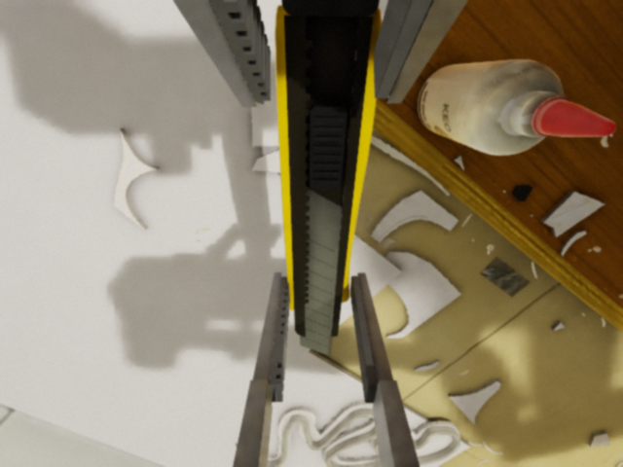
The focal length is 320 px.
The small red plastic cap seen at <553, 115> is how far from the camera?
A. 0.031 m B. 0.146 m C. 0.067 m
B.

Depth reading at point <595, 206>?
A. 0.053 m B. 0.167 m C. 0.297 m D. 0.094 m
C.

From this vantage point, how far off is the yellow utility knife seen at <321, 53>?
A. 0.089 m B. 0.133 m
A.

depth of the white glue bottle seen at <480, 90>
A. 0.313 m B. 0.177 m C. 0.552 m
B.

Please report the distance between the lens and the white curved foam scrap seen at <436, 213>.
A. 0.304 m B. 1.192 m C. 0.602 m D. 2.360 m
A.

Point <494, 412> and point <529, 77>: which of them is farther from the lens?
A. point <494, 412> B. point <529, 77>
A.

Which is at a greater distance from the camera, point <11, 262> or point <20, 36>?
A. point <11, 262> B. point <20, 36>
A.

How far is point <176, 241> from where the picture was taken?
A. 0.318 m B. 0.965 m C. 0.554 m D. 1.683 m
A.

